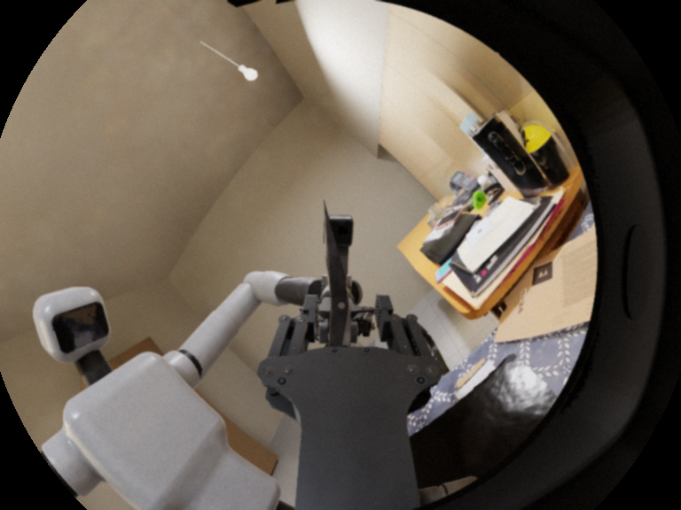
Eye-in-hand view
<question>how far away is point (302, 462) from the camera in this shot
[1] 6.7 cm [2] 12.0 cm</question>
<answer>1</answer>
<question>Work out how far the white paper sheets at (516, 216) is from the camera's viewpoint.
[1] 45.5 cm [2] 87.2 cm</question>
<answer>1</answer>
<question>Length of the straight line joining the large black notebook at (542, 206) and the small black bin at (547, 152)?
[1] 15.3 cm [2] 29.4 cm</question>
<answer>1</answer>
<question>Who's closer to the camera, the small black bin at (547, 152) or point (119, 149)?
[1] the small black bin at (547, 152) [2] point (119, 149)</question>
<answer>1</answer>
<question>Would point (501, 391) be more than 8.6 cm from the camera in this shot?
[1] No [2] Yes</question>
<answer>2</answer>
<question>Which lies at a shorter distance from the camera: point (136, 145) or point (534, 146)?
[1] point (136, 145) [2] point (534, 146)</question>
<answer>2</answer>
